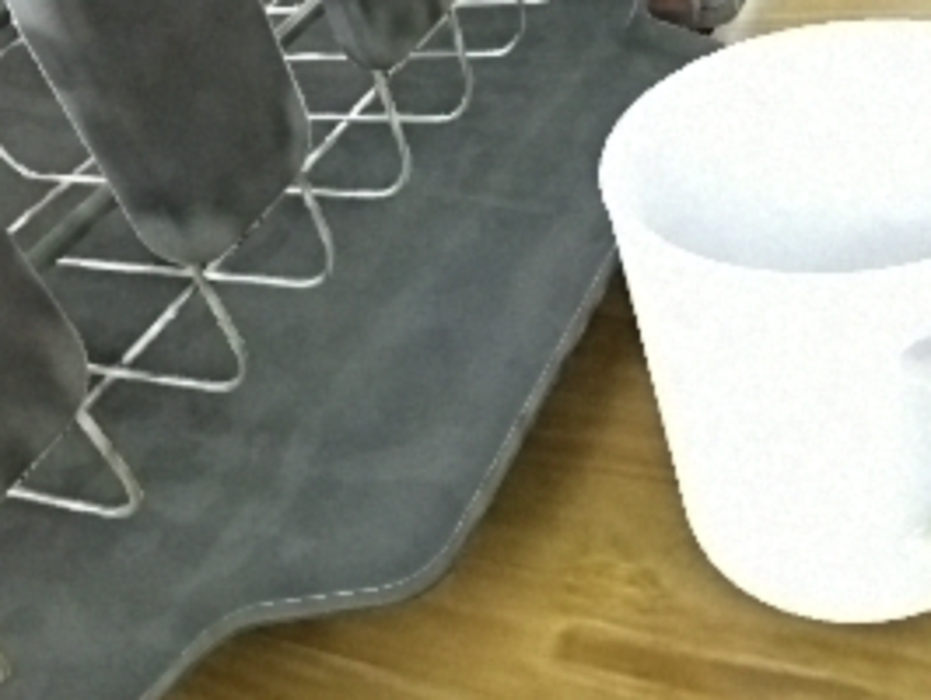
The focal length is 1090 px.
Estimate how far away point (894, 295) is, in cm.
13.9
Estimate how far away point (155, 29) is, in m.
0.155
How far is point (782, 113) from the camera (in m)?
0.196
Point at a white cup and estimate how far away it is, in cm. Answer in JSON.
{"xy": [929, 295], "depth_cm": 13.9}
